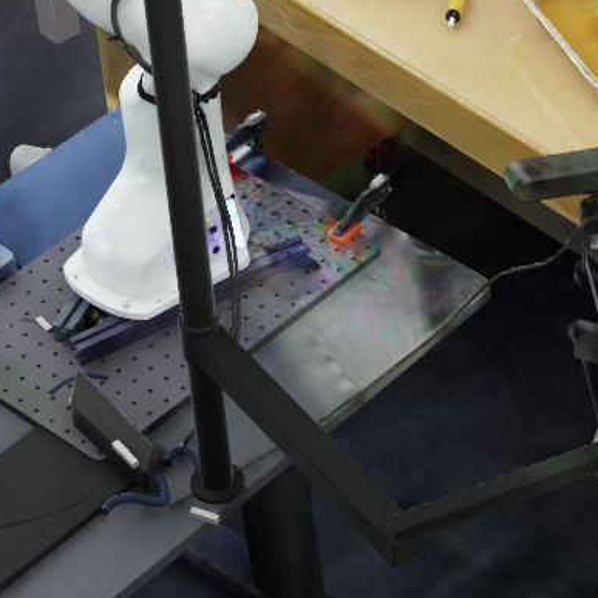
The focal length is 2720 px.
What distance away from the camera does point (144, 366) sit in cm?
303.0

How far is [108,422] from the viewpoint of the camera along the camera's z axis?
2.92m

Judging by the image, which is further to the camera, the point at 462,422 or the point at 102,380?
the point at 462,422

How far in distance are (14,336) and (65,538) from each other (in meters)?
0.32

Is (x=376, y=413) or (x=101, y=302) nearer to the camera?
(x=101, y=302)

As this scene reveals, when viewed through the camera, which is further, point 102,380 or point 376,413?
point 376,413

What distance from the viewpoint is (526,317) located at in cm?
415.6

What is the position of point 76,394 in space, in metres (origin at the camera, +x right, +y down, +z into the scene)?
(-0.241, 0.104, 2.954)

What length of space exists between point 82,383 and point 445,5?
2.497 ft

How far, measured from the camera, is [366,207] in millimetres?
3184

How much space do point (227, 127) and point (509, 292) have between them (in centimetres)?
51.3

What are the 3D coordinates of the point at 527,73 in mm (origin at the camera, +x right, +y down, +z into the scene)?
(277, -273, 3282)

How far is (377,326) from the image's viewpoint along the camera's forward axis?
306.9 centimetres

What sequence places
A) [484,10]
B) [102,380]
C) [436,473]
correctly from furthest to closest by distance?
[436,473] > [484,10] > [102,380]

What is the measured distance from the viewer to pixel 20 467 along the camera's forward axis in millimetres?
2931

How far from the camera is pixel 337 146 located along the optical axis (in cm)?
426.8

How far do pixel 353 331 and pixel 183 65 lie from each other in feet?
2.04

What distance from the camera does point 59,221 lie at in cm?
324.9

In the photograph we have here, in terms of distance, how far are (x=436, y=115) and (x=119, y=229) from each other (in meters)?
0.48

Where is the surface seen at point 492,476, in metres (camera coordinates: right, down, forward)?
(0.276, 0.254, 3.904)

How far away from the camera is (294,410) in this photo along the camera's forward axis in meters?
2.66

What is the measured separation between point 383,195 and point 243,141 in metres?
0.21

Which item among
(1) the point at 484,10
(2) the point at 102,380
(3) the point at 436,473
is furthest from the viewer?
(3) the point at 436,473
